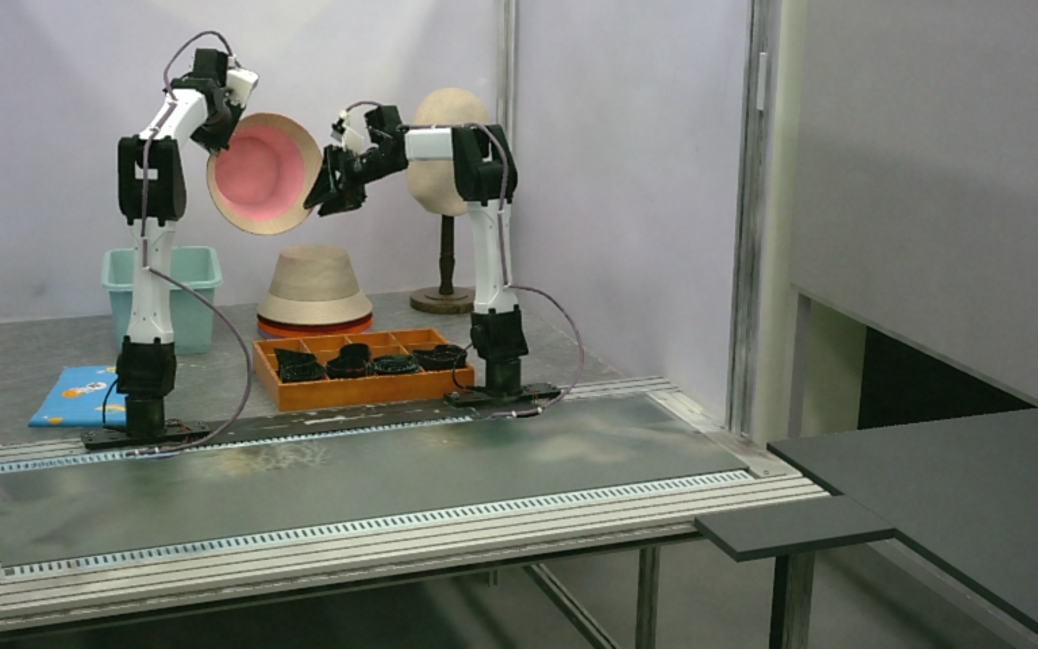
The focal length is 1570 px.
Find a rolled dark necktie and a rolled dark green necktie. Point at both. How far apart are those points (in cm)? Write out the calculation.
Rolled dark necktie: at (353, 358), depth ≈ 278.3 cm
Rolled dark green necktie: at (289, 360), depth ≈ 275.3 cm
Offset in the image plane ≈ 10.8 cm
Depth offset = 278.3 - 275.3 = 3.0 cm
Straight-line distance = sqrt(offset in the image plane^2 + depth offset^2) = sqrt(10.8^2 + 3.0^2) = 11.2 cm
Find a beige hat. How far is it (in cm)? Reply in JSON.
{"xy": [314, 298], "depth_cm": 305.9}
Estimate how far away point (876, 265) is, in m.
3.513
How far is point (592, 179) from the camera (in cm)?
314.5
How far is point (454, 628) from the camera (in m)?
3.571
